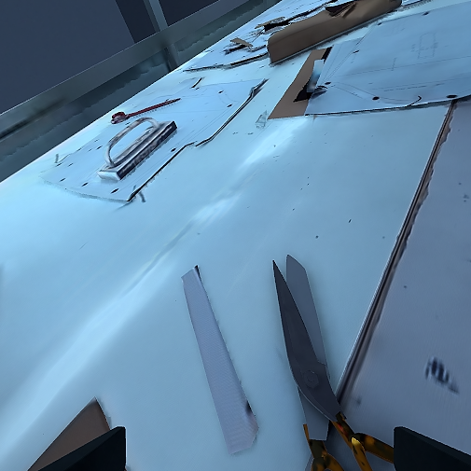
With respect to the fingers, the orange handled scissors at column 294, row 318 are located on the right.
The long pale strip at column 210, row 339 sits 19 centimetres from the gripper's fingertips.
To point right at the spot at pixel column 191, row 292, the image-frame shift for the gripper is up.
From the end effector fingertips to the spot at pixel column 321, row 408 it is 13 centimetres.
The fingertips would draw even with the orange handled scissors at column 294, row 318 after a forward move of 16 centimetres.
From the viewpoint of this photo, the spot at pixel column 191, row 292 is 31 centimetres away.
Taken left-right from the claw, the spot at pixel column 191, row 292 is located 7 centimetres to the left.
